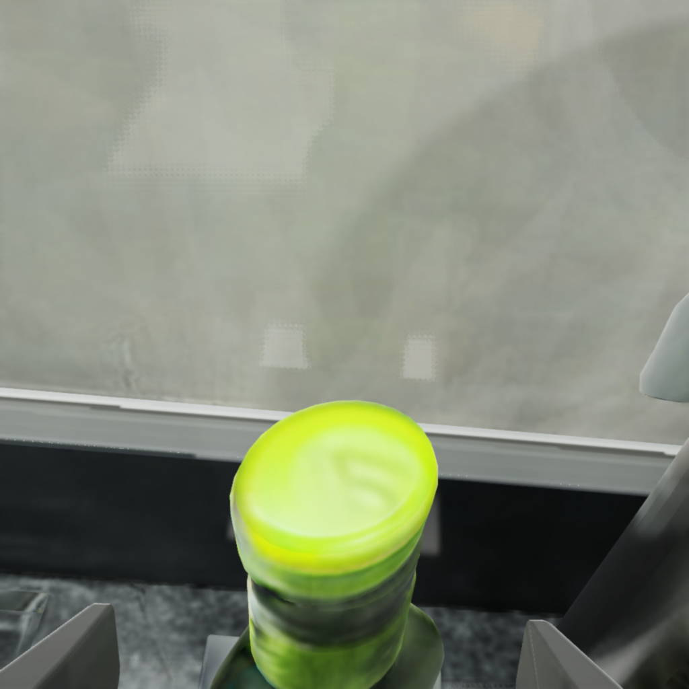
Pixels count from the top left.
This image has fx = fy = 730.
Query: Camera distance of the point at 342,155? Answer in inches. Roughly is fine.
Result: It's 7 inches away.
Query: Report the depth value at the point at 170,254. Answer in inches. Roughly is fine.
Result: 8 inches.
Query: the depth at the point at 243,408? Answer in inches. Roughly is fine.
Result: About 11 inches from the camera.
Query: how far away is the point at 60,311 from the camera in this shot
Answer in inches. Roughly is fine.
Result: Approximately 9 inches.
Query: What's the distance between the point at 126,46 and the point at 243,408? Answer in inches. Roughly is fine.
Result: Roughly 5 inches.
